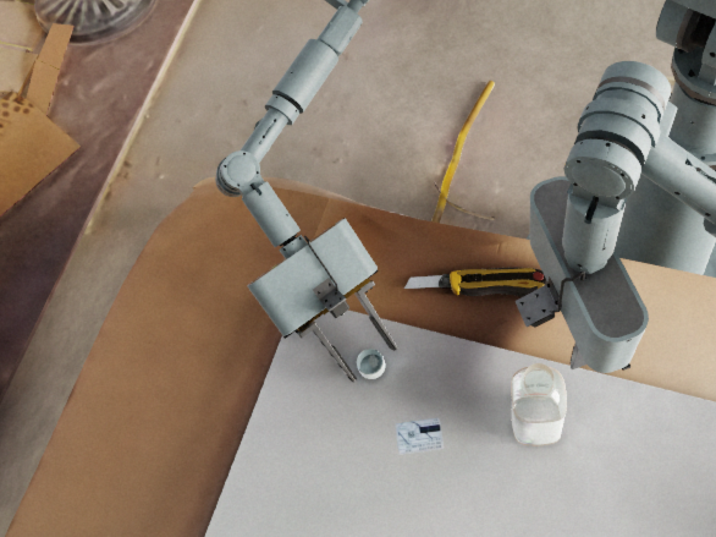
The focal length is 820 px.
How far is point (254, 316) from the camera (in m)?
1.230
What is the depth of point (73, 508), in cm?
116.0
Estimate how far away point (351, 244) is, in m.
1.100
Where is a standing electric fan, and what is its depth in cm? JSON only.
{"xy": [116, 4], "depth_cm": 268.5}
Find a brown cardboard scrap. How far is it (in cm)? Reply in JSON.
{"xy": [36, 143], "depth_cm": 246.7}
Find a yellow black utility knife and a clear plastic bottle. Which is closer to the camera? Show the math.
Yellow black utility knife: at (460, 280), depth ≈ 119.1 cm
Clear plastic bottle: at (539, 416), depth ≈ 94.1 cm
Compare the depths: 94.1 < 119.1
Closer to the camera: clear plastic bottle
